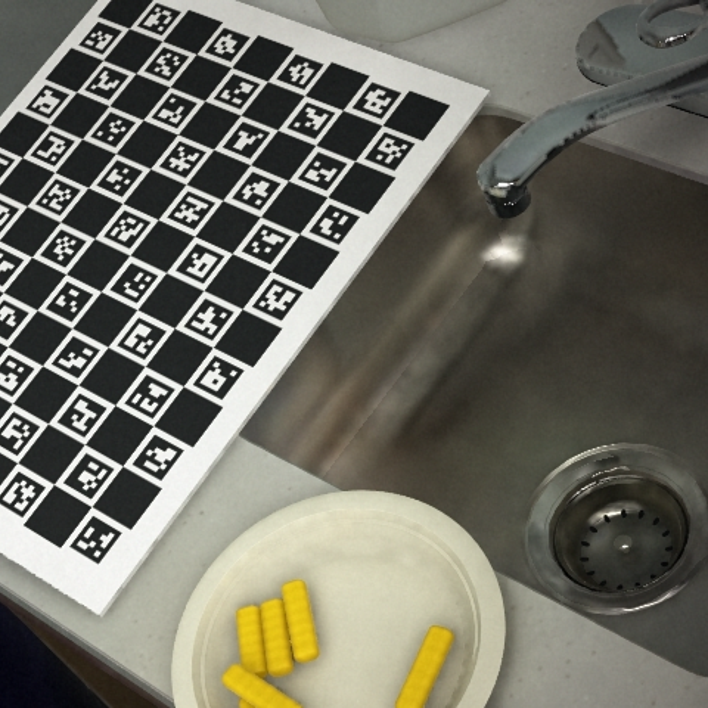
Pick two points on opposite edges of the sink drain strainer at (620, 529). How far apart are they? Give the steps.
True size: about 7.2 cm
Opposite edges: (620, 476), (620, 592)
Size in pixels = 592 - 476 = 116 px
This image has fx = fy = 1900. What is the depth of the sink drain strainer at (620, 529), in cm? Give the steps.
Distance from the camera = focal length * true size / size in pixels = 1900 * 7.2 / 116 = 117.9 cm
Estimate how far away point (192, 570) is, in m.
1.06
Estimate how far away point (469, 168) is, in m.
1.23
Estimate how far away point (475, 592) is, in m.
0.96
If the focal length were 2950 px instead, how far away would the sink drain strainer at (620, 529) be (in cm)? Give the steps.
Distance from the camera = focal length * true size / size in pixels = 2950 * 7.2 / 116 = 183.1 cm
